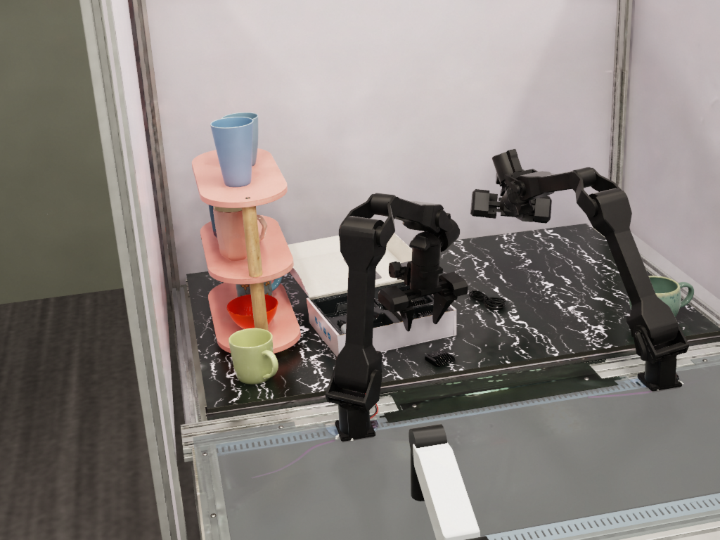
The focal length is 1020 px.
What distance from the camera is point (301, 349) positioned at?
220.5cm

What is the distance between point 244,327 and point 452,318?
0.452 m

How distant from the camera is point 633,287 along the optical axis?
6.463 ft

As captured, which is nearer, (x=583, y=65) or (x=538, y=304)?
(x=538, y=304)

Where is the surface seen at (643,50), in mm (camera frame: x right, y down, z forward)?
(723, -561, 2598)

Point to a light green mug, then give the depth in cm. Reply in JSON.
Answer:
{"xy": [242, 344], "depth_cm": 211.0}

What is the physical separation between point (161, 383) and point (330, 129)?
46.18 inches

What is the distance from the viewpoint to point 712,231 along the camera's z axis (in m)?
2.370

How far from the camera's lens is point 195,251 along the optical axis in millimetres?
2620

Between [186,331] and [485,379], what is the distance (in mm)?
727

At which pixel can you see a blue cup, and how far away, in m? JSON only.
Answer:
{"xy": [235, 144], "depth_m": 2.056}

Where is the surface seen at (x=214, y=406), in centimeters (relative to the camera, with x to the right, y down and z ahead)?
(-28.6, 26.8, 200.1)

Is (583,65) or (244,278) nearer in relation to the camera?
(244,278)

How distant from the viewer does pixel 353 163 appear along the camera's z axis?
2630mm

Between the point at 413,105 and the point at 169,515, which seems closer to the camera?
the point at 169,515

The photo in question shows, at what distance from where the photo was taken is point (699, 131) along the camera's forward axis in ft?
7.788

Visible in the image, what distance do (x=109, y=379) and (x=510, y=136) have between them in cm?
183.2

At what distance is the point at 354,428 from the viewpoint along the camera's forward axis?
1.843 m

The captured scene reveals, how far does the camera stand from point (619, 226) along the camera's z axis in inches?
78.42
